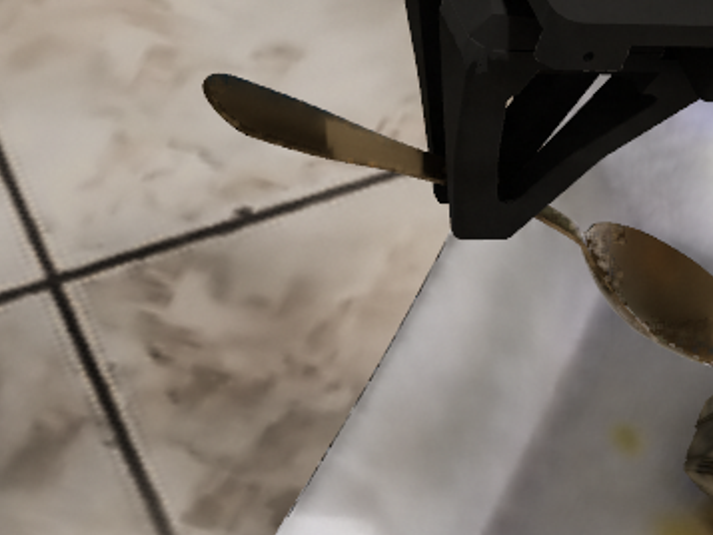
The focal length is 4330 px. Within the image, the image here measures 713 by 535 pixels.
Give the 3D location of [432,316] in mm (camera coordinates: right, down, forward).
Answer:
(19, 13, 1111)

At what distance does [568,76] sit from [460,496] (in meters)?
0.162

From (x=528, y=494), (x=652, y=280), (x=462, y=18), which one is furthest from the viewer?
(x=528, y=494)

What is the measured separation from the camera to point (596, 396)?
113.7 centimetres

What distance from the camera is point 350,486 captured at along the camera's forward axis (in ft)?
3.542

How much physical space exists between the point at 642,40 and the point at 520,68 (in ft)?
0.122

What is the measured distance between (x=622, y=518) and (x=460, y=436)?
47 mm

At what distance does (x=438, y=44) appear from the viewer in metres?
0.962

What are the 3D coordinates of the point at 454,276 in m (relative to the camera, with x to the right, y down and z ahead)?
(0.025, 0.002, 1.119)

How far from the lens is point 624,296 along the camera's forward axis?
103.6 cm

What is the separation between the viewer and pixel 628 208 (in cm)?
116.9

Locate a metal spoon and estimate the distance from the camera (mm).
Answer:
[636, 280], 1044 mm

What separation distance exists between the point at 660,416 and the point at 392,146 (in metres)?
0.187

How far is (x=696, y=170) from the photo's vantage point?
1161 mm

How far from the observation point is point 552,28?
35.02 inches

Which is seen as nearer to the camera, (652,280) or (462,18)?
(462,18)

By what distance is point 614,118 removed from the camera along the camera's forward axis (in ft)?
3.155
